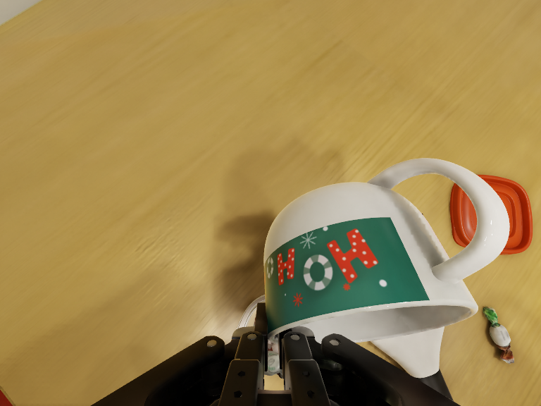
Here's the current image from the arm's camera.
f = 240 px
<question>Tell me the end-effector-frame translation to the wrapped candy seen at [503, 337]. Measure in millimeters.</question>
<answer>right: 296, down: 99, forward: 137</answer>
